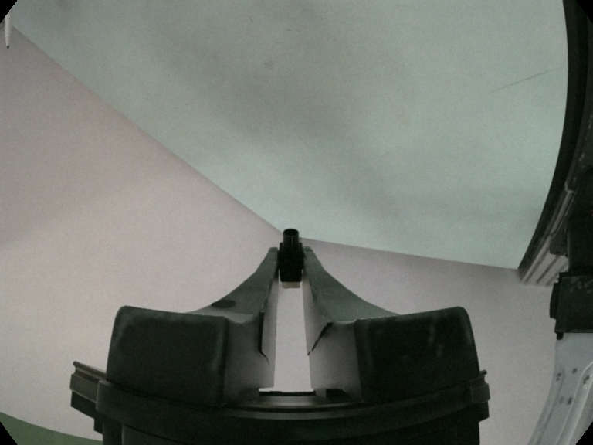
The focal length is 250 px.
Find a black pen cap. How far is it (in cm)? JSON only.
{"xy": [286, 249], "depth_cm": 13.8}
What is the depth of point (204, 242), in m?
0.66
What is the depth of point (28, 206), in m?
0.31
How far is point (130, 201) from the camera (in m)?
0.50
